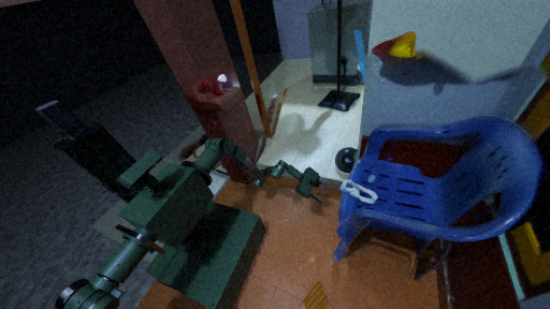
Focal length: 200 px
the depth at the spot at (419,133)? Looks like 36.1 in.
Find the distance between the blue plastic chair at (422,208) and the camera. Somewhere near 34.8 in.
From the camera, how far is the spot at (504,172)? 23.2 in, roughly.
